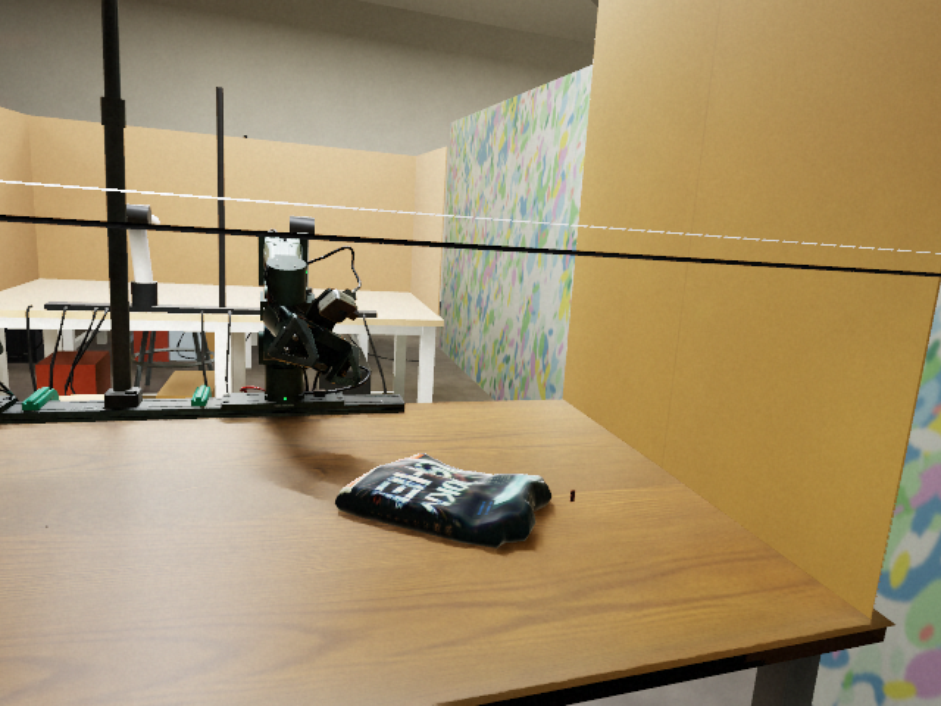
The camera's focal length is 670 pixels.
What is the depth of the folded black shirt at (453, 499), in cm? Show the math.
True span ≈ 23.0 cm
Opposite edges: (354, 480), (534, 516)
Span in pixels = √((534 − 354)² + (516 − 480)²) = 184 px
Distance from the camera = focal length × true span / span in pixels = 670 × 23.0 / 184 = 83.8 cm
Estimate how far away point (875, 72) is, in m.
0.68
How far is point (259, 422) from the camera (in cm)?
111.8
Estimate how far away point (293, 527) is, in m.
0.78
